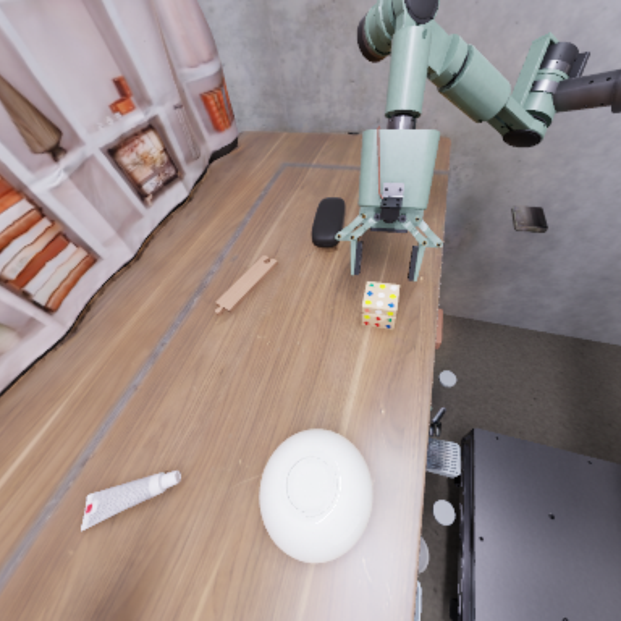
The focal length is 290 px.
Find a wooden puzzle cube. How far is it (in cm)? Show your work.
Location: (382, 312)
Endpoints: (377, 326), (382, 283)
Size in pixels = sqrt((382 - 377)^2 + (326 - 283)^2) = 43 px
Actual size: about 7.4 cm
Distance from the camera = focal length * actual size / size in pixels = 290 * 7.4 / 43 = 49.9 cm
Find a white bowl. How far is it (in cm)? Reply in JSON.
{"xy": [311, 523], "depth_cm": 29.6}
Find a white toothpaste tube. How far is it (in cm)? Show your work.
Location: (101, 511)
Endpoints: (84, 513), (161, 477)
Size in pixels = sqrt((161 - 84)^2 + (513 - 477)^2) = 85 px
Actual size: about 10.5 cm
Distance from the camera = focal length * actual size / size in pixels = 290 * 10.5 / 85 = 35.8 cm
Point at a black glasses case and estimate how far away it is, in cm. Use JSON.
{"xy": [327, 220], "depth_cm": 62.6}
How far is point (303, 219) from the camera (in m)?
0.710
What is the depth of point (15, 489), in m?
0.396
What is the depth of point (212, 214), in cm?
75.7
